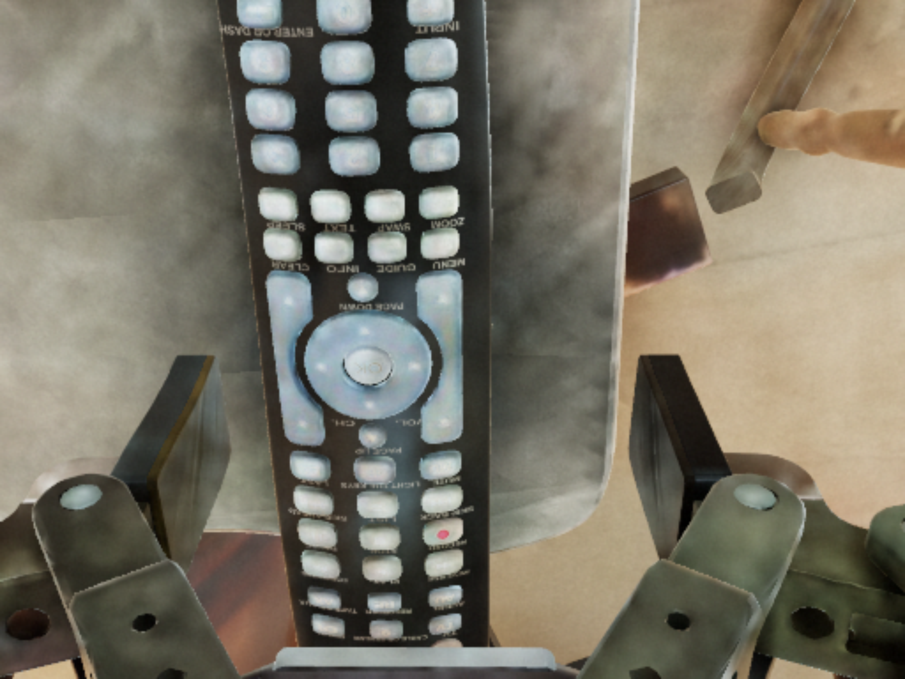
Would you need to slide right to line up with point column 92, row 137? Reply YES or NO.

NO

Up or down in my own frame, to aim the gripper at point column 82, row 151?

Shift up.

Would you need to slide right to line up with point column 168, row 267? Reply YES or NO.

NO

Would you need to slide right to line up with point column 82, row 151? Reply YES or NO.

NO

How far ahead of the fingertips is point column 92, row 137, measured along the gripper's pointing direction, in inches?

I'd say 1.5 inches.

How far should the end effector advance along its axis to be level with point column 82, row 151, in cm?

Something like 3.8 centimetres.

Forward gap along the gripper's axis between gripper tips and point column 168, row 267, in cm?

Around 3.8 centimetres to go.

